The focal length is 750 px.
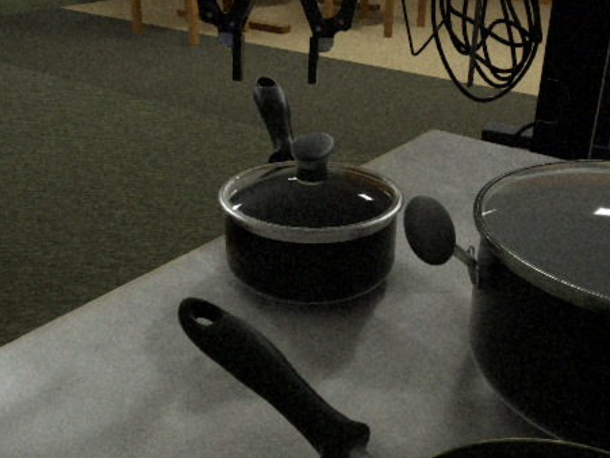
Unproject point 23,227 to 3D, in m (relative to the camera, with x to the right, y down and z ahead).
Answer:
(-0.635, -0.003, 1.742)

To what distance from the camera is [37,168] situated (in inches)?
81.54

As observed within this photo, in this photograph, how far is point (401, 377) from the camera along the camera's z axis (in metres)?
0.512

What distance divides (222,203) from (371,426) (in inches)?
8.67

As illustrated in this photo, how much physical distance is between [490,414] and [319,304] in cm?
17.2

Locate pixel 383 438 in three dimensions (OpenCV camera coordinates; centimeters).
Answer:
(4.8, 12.9, 45.8)

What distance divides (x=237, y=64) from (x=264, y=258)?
0.540 feet

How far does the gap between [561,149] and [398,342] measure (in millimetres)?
719

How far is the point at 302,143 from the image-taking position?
0.596 metres

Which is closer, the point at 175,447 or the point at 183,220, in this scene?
the point at 175,447

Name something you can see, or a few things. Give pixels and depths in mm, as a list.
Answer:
- large clear glass lid [602,238]: 424 mm
- small black saucepan [302,283]: 576 mm
- small clear glass lid [303,197]: 580 mm

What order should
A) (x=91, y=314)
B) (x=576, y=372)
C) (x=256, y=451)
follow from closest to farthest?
1. (x=576, y=372)
2. (x=256, y=451)
3. (x=91, y=314)

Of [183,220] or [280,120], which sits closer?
[280,120]

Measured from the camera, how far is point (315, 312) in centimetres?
58.7

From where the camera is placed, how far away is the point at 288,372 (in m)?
0.417

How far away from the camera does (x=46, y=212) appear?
181.5cm

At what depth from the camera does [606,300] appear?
15.11 inches

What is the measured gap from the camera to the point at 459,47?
113.6cm
